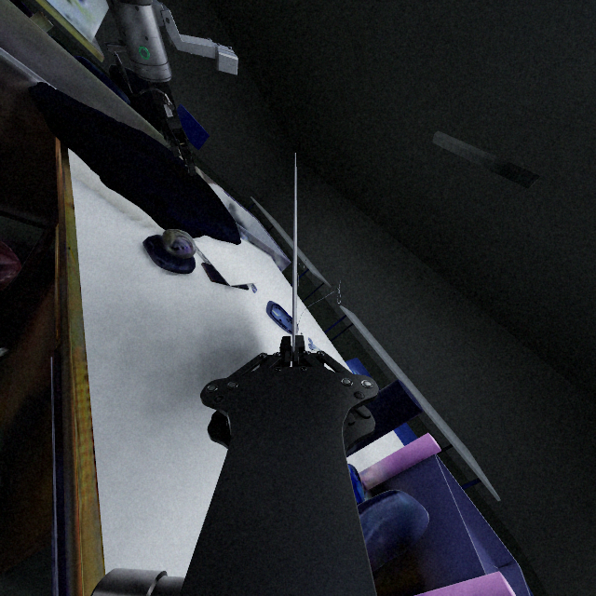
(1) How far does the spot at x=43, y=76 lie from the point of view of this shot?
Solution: Its depth is about 76.5 centimetres.
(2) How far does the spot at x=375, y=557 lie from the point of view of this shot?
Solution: Its depth is about 26.9 centimetres.
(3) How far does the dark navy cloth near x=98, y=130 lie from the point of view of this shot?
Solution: Its depth is about 47.1 centimetres.
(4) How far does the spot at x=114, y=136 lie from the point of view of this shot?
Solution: Its depth is about 50.6 centimetres.
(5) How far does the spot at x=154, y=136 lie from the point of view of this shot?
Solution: Its depth is about 105.8 centimetres.
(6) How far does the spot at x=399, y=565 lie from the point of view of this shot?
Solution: Its depth is about 26.8 centimetres.
